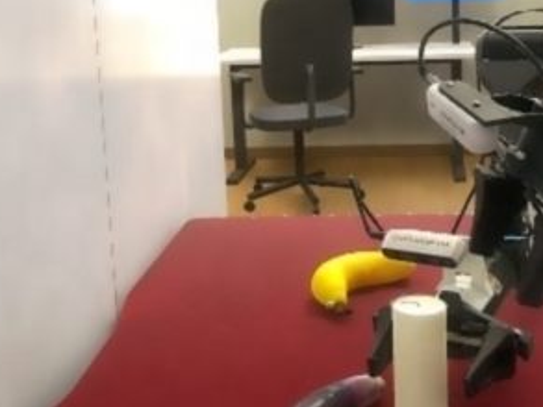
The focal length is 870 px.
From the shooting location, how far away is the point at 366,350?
107.7 cm

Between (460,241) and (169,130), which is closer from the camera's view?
(460,241)

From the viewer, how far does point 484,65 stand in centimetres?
101.8

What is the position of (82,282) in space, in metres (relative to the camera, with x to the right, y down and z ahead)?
(-0.241, 0.099, 1.153)

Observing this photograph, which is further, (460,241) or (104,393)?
(104,393)

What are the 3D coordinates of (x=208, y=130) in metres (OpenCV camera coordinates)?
(-0.134, -0.158, 1.872)

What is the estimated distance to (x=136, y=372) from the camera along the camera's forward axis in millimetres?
1062

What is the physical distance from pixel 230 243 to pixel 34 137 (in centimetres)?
57.8

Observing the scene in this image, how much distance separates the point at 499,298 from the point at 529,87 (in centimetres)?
25.0

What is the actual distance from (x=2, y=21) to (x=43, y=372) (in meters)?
0.40

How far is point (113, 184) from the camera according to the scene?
1.27 meters

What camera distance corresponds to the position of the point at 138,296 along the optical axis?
130.0 cm

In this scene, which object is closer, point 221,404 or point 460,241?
point 460,241

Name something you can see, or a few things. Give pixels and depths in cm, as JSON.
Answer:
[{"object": "yellow plush banana", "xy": [367, 265], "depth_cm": 126.2}, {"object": "white candle", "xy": [410, 343], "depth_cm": 79.4}]

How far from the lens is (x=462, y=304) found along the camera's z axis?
87.0 centimetres

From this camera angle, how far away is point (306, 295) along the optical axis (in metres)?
1.26

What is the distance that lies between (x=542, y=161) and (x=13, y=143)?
0.57 m

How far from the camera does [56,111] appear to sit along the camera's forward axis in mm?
1056
